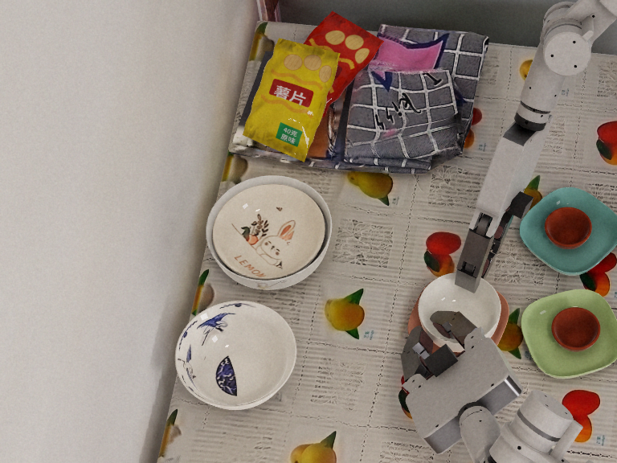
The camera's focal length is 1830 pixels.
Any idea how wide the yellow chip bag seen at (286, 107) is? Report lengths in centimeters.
roughly 11 cm
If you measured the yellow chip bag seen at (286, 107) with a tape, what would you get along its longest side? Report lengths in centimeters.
Roughly 18 cm at its longest.
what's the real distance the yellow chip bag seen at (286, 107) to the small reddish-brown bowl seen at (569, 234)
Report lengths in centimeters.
Around 50 cm, point to point.
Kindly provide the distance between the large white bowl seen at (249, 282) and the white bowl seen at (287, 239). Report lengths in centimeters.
About 13 cm.
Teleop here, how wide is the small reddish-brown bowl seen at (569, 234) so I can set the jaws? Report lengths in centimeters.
Roughly 8 cm.
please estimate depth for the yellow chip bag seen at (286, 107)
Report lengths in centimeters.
Depth: 300 cm.
